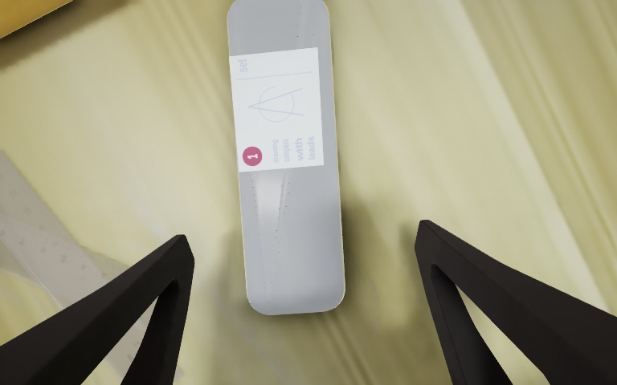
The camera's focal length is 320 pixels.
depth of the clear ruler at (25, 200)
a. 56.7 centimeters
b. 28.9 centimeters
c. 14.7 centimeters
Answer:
c.
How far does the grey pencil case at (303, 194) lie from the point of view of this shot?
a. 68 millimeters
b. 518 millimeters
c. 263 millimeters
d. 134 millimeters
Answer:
d.
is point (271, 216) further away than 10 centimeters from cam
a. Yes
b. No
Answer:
a.
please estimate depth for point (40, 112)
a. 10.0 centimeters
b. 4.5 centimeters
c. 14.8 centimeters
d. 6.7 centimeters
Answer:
c.
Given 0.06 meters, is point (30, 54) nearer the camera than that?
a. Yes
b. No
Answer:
b.
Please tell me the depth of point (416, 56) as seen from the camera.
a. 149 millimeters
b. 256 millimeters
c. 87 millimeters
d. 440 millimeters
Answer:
a.
